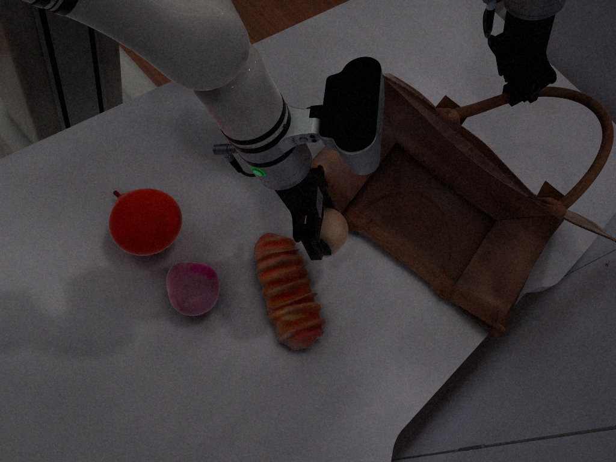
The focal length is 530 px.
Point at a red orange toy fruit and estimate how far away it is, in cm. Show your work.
Pixel: (157, 221)
Edge pixels: (109, 221), (182, 221)
Apparent size = 182 - 109 = 73 px
Physical size: about 8.2 cm
Depth = focal length * physical size / apparent size = 530 * 8.2 / 73 = 59.5 cm
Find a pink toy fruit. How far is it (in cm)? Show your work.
Pixel: (196, 284)
Edge pixels: (193, 262), (193, 315)
Apparent size = 315 - 262 = 53 px
Physical size: about 6.2 cm
Depth = focal length * physical size / apparent size = 530 * 6.2 / 53 = 62.0 cm
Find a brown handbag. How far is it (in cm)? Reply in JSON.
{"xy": [428, 187], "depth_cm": 81.8}
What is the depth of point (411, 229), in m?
0.771
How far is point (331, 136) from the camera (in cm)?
42.1
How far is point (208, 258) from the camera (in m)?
0.675
